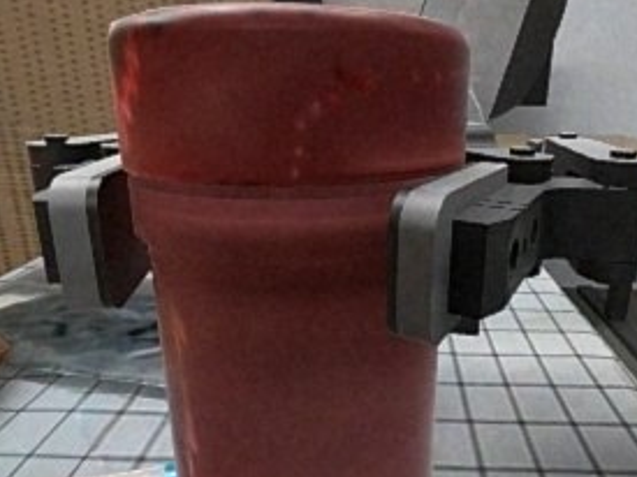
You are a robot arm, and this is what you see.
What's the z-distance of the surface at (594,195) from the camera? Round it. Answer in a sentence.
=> From where the picture was taken, the surface at (594,195) is about 9 centimetres away.
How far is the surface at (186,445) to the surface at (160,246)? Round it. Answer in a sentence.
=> The real-world distance between the surface at (186,445) and the surface at (160,246) is approximately 4 centimetres.
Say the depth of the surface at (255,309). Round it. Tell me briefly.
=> The surface at (255,309) is at a depth of 7 centimetres.
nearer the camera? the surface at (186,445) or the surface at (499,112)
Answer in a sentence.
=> Between the surface at (186,445) and the surface at (499,112), the one more in the foreground is the surface at (186,445).
